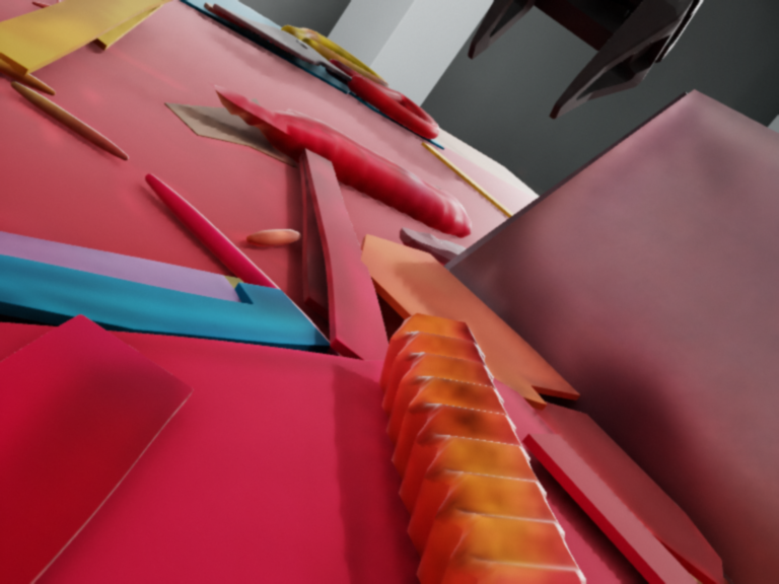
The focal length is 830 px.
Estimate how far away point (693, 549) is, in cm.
17.1
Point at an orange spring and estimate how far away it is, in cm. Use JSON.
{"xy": [487, 508], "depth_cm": 8.8}
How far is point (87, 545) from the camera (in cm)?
6.7
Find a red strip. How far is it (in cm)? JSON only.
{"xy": [641, 546], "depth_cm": 13.1}
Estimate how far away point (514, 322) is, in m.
0.223
